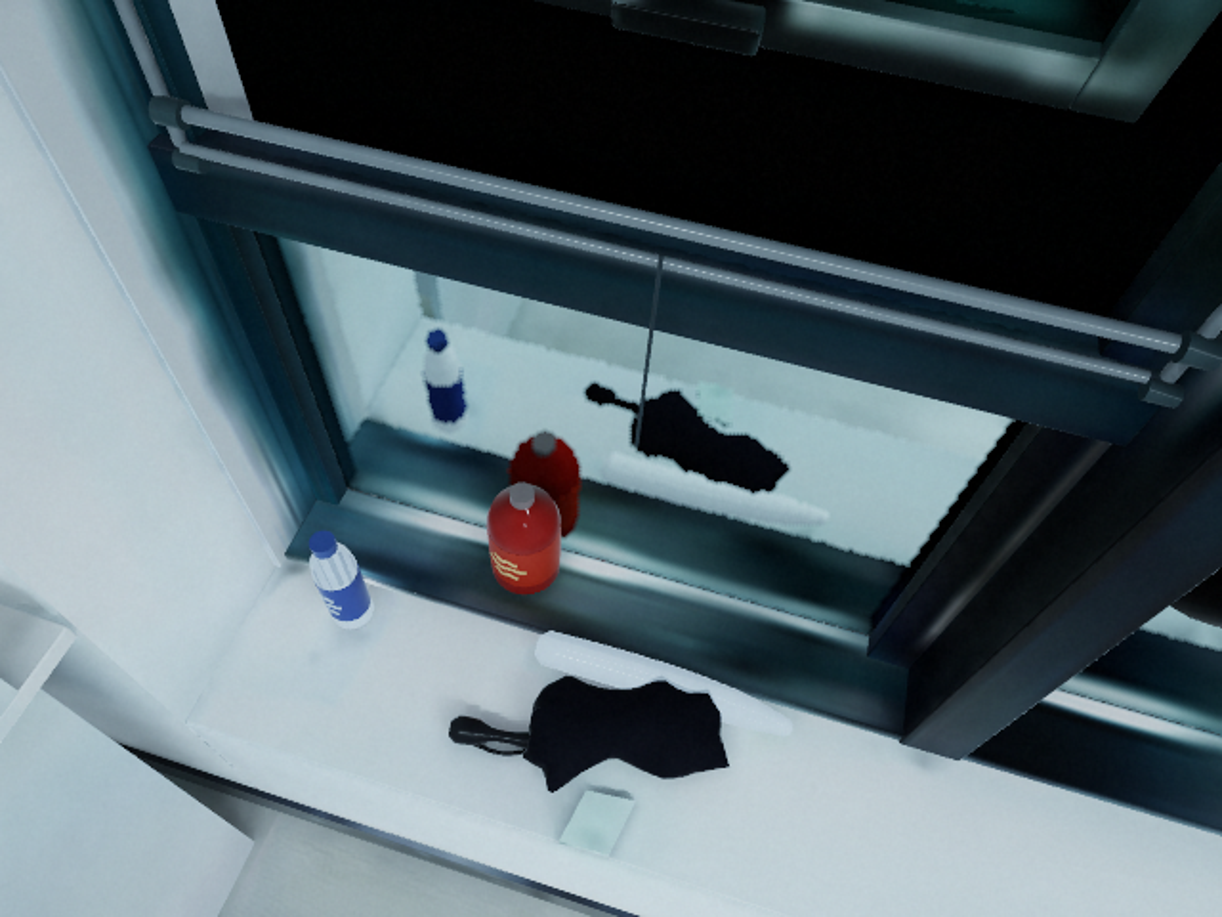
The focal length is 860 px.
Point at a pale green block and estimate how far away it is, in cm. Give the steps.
Position in the image: (602, 833)
Edge pixels: (582, 849), (610, 794)
Span in the image = √((610 − 582)² + (849 − 794)²) = 62 px
Real span ≈ 7.2 cm
Depth = focal length × real span ÷ span in the image = 860 × 7.2 ÷ 62 = 99.9 cm
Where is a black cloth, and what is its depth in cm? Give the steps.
Position in the image: (650, 738)
Edge pixels: (462, 745), (721, 716)
Span in the image = √((721 − 462)² + (745 − 716)²) = 261 px
Real span ≈ 33.7 cm
Depth = focal length × real span ÷ span in the image = 860 × 33.7 ÷ 261 = 111.0 cm
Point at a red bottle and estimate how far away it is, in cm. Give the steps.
Position in the image: (516, 545)
Edge pixels: (488, 539), (560, 539)
Span in the image = 560 − 488 = 72 px
Real span ≈ 9.7 cm
Depth = focal length × real span ÷ span in the image = 860 × 9.7 ÷ 72 = 115.9 cm
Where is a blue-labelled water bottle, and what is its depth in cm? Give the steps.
Position in the image: (358, 604)
Edge pixels: (320, 597), (363, 578)
Span in the image = √((363 − 320)² + (597 − 578)²) = 47 px
Real span ≈ 5.9 cm
Depth = focal length × real span ÷ span in the image = 860 × 5.9 ÷ 47 = 108.0 cm
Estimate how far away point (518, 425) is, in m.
1.061
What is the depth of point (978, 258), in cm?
161.9
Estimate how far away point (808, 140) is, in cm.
153.3
